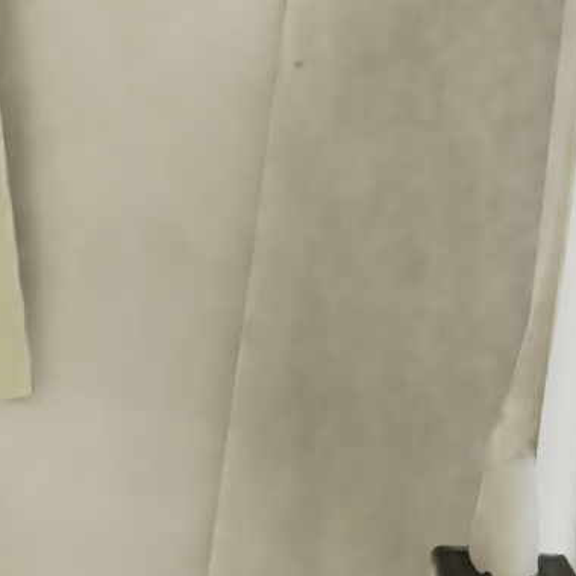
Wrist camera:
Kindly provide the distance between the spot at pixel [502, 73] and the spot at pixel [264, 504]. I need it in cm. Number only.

10.8

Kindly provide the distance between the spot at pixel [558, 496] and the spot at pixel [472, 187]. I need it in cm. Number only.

6.8

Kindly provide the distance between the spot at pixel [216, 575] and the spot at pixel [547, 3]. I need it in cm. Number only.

14.5

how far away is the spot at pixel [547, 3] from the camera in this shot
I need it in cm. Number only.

23.5

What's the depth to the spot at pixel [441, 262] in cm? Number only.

24.6

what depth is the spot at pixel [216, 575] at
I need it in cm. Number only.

25.8

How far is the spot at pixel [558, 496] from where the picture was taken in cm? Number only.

22.9

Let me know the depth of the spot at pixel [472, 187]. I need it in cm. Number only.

24.3

